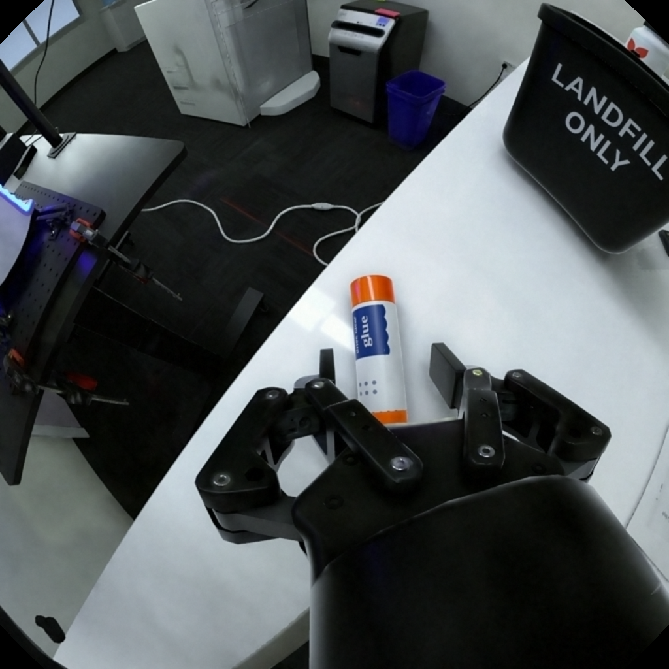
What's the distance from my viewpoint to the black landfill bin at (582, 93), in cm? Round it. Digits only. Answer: 12
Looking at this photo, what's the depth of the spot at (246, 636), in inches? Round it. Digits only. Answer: 5
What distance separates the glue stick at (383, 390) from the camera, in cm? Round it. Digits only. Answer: 16
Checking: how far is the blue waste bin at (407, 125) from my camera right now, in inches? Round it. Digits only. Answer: 45
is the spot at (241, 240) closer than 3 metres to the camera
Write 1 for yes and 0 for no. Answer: 1
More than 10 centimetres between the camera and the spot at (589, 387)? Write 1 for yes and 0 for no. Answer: 1
